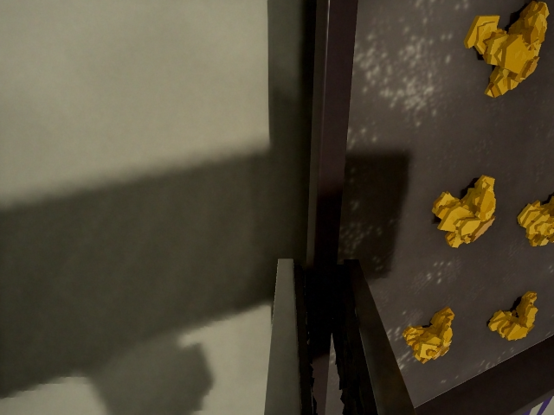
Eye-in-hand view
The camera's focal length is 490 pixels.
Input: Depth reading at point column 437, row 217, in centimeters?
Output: 16.6
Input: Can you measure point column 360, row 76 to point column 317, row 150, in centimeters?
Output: 3.2
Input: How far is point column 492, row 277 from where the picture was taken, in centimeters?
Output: 20.3
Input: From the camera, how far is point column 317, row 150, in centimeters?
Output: 10.3
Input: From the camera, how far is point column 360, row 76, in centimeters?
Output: 12.3
